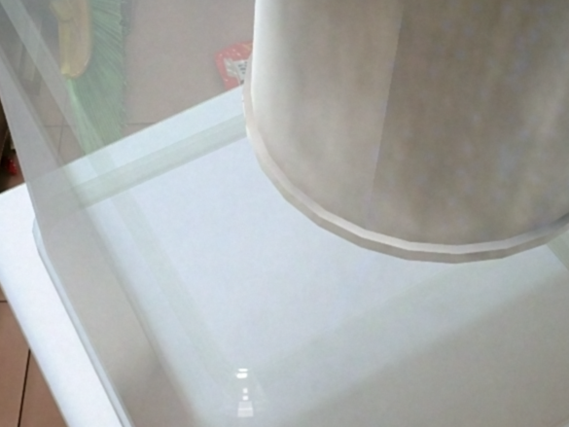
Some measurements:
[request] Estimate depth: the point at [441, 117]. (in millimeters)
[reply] 150mm
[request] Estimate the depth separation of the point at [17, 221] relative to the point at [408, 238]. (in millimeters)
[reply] 178mm
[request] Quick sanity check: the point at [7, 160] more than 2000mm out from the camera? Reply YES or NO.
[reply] NO
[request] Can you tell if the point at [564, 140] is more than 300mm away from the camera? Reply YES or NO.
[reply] NO
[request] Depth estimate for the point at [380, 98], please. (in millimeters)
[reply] 152mm
